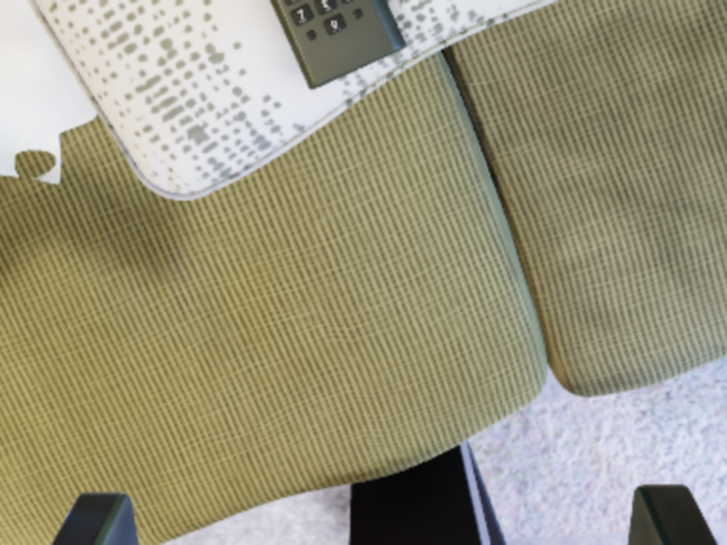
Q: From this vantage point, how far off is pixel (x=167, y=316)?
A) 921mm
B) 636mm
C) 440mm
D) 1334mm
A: B
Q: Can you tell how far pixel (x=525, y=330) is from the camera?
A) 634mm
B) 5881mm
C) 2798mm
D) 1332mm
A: A
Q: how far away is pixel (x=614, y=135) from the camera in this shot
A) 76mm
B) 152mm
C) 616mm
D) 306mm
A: C
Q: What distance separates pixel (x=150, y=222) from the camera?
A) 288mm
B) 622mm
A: B
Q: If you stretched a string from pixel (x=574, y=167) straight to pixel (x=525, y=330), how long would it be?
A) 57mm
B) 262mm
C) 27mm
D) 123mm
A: D
